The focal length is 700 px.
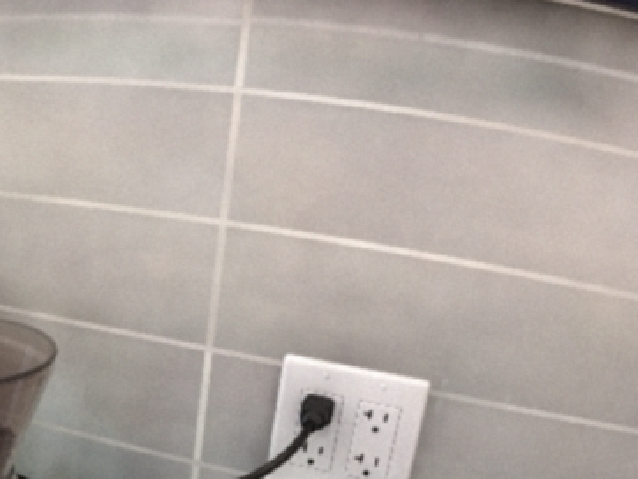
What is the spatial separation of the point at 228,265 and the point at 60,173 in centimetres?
16.4

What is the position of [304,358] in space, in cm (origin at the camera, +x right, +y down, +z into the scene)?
(-1.1, 9.2, 53.4)

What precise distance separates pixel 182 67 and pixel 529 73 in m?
0.263

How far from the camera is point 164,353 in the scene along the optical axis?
1.824 feet

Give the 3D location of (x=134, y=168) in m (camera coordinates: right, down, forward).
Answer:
(-0.146, -0.059, 0.543)

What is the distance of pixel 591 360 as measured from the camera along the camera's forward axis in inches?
19.89

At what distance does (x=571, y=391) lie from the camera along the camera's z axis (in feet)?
1.672

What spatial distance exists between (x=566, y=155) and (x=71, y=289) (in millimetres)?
412

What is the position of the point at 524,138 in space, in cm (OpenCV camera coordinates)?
(15.1, -7.6, 49.7)

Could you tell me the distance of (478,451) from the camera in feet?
1.723

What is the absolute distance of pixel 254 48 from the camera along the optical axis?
1.703 ft

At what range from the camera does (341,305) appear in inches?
20.87

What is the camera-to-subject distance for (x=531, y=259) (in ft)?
1.658

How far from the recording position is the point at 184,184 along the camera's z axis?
21.20 inches

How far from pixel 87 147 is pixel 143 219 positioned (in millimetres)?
78

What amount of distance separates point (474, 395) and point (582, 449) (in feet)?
0.333

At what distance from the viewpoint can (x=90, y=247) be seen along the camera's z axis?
1.824 feet

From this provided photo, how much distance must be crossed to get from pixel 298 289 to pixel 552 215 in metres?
0.201
